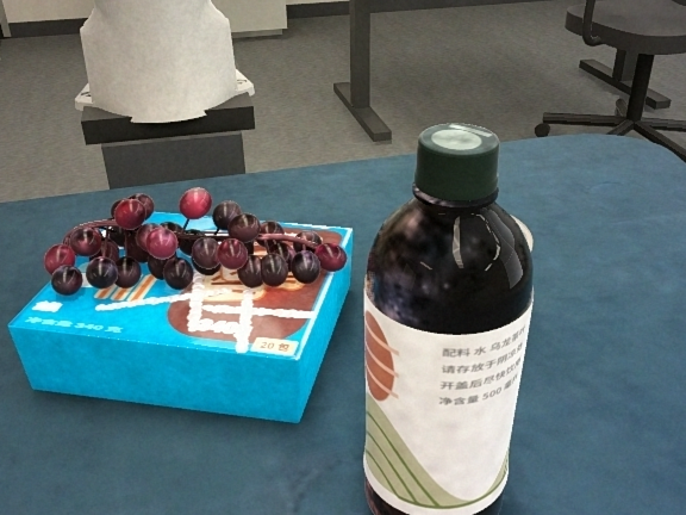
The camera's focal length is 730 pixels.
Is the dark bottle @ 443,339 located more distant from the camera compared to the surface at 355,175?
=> no
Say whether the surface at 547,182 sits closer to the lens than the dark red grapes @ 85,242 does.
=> no
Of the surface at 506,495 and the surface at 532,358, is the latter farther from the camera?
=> yes
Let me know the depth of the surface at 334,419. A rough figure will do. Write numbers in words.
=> forty centimetres
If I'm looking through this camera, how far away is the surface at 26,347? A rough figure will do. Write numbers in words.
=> forty centimetres
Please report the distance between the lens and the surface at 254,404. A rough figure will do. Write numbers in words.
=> forty centimetres
